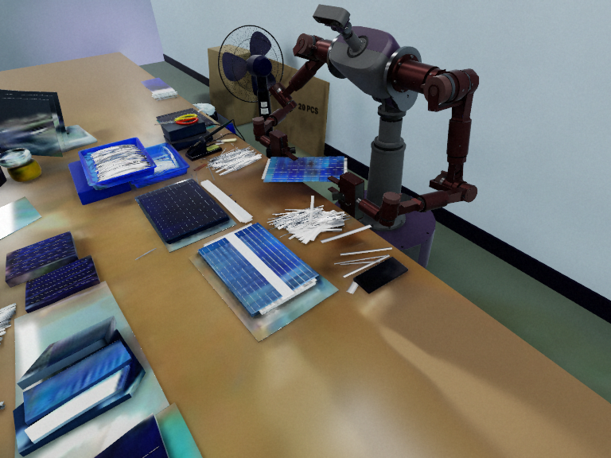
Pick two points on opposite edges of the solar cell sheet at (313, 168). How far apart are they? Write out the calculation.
Physical size ≈ 33.5 cm
Edge pixels: (265, 168), (346, 168)
Apparent size = 346 - 265 = 81 px
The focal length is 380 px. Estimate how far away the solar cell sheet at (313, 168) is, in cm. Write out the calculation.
Distance from the camera = focal length * physical size / apparent size = 380 * 33.5 / 81 = 157.2 cm
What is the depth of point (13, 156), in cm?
158.0
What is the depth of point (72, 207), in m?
1.386
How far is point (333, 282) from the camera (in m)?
1.035
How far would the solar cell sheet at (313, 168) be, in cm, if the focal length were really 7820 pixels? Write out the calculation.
Distance from the camera = focal length * physical size / apparent size = 7820 * 33.5 / 81 = 3234.2 cm
